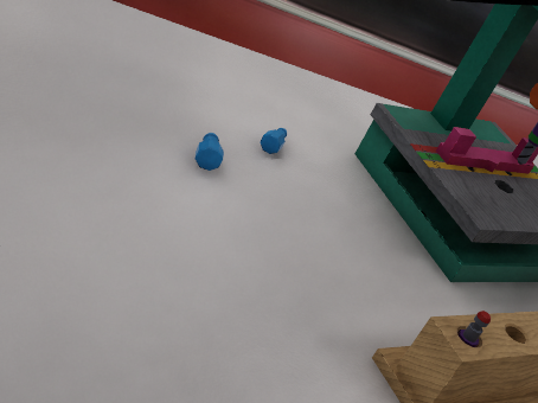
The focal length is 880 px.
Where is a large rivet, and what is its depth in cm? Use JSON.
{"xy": [212, 159], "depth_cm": 70.7}
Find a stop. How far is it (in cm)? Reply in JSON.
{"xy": [486, 158], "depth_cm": 80.8}
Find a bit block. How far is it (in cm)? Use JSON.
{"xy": [518, 360], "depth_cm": 59.7}
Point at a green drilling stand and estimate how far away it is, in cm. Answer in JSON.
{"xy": [402, 159], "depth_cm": 83.1}
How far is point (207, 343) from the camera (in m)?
0.557
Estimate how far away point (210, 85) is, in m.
0.832
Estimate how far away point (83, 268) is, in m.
0.559
